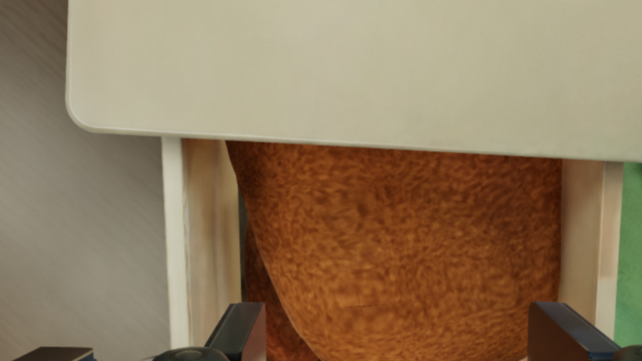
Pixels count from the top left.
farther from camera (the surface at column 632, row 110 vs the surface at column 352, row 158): surface at column 352, row 158
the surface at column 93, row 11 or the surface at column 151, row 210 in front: surface at column 93, row 11
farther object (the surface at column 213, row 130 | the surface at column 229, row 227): surface at column 229, row 227
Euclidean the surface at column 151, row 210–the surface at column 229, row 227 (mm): 47
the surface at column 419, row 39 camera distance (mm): 160
